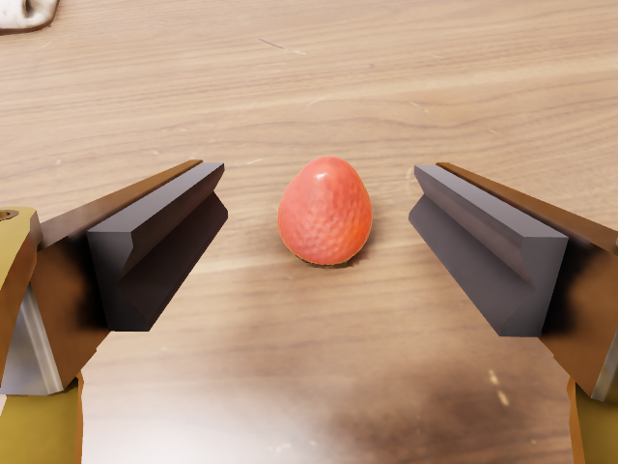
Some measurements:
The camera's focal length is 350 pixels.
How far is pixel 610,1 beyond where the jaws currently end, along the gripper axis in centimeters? Around 19.0 cm.
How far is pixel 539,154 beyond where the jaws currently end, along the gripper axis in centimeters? Around 6.9 cm.
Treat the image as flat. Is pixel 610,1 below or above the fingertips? Above.
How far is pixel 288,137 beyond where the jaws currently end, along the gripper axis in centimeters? Around 8.0 cm.
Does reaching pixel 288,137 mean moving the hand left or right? Left.
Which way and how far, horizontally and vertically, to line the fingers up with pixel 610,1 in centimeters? Right: 22.7 cm and up: 10.0 cm.
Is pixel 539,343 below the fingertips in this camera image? Yes.
